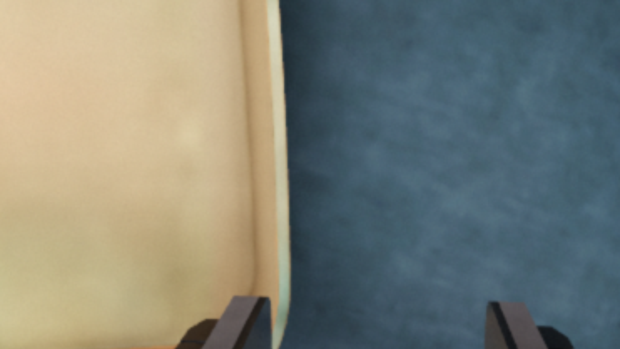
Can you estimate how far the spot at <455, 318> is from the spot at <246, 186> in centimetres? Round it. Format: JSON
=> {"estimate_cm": 8}
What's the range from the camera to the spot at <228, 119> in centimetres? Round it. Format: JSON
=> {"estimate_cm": 23}
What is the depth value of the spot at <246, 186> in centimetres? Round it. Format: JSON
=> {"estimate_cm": 23}
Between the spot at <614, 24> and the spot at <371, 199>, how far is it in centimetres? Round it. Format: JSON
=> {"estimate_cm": 9}
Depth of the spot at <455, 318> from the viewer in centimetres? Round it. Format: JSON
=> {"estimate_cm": 25}
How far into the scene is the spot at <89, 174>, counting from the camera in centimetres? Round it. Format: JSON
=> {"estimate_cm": 23}
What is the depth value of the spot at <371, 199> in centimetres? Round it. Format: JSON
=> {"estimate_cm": 24}
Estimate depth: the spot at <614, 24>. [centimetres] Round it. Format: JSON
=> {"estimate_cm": 24}
